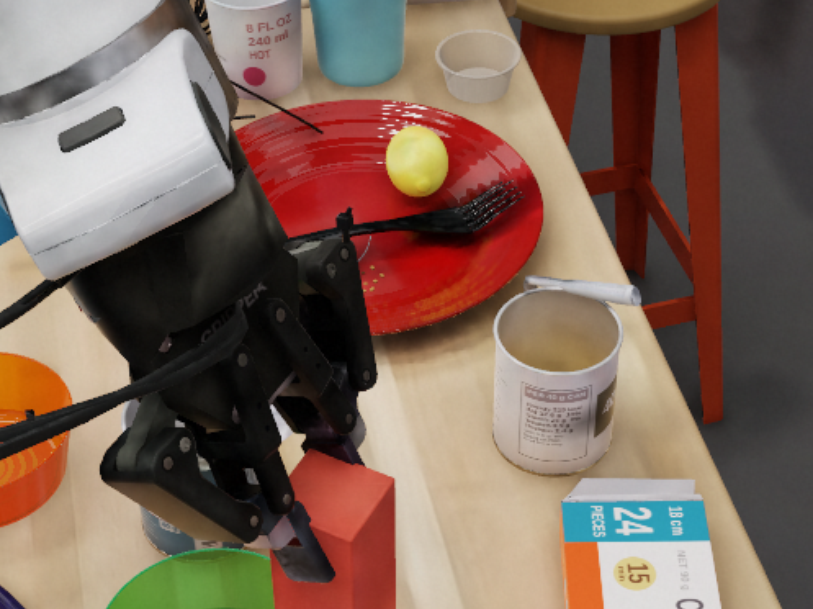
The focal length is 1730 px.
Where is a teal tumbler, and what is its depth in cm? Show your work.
Pixel: (368, 31)
Edge pixels: (309, 0), (406, 0)
Size in pixels = 406 - 309 = 97 px
Actual size ≈ 7.4 cm
Distance = focal length · actual size / size in pixels = 1730 · 7.4 / 97 = 132.0 cm
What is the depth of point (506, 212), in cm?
121.3
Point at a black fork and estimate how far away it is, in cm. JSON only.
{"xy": [422, 220], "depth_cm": 120.3}
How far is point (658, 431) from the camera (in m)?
1.081
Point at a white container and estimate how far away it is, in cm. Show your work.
Pixel: (570, 413)
Edge pixels: (549, 476), (571, 280)
Size in pixels = √((571 - 549)² + (476 - 280)²) = 197 px
Actual size ≈ 11.9 cm
Distance = focal length · actual size / size in pixels = 1730 · 11.9 / 197 = 104.5 cm
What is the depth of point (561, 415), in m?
1.017
